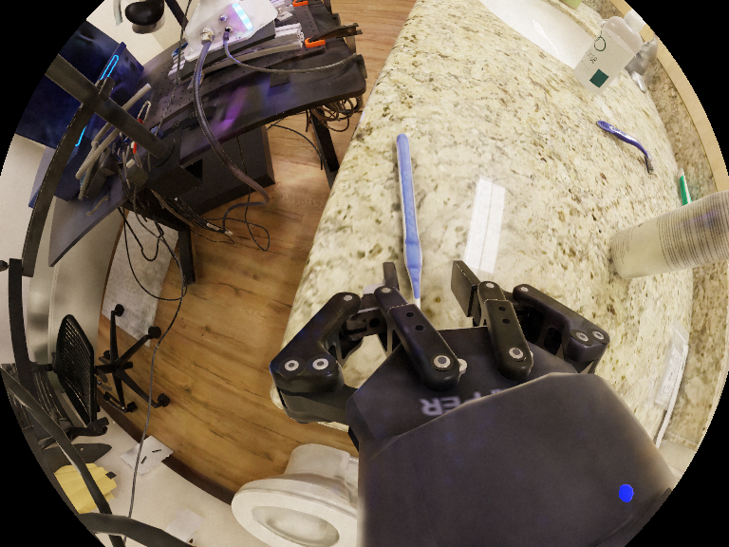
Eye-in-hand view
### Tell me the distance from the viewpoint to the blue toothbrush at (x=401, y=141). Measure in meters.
0.191 meters or so.

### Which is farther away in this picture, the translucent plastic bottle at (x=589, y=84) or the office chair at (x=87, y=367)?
Looks like the office chair.

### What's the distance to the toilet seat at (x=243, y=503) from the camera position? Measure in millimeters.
Looks like 527 millimeters.

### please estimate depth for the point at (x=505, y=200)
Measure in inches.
It's 7.6 inches away.

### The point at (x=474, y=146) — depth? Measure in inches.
Roughly 7.9 inches.

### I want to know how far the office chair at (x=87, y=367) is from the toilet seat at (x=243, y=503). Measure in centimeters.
Straight line: 83.4 centimeters.

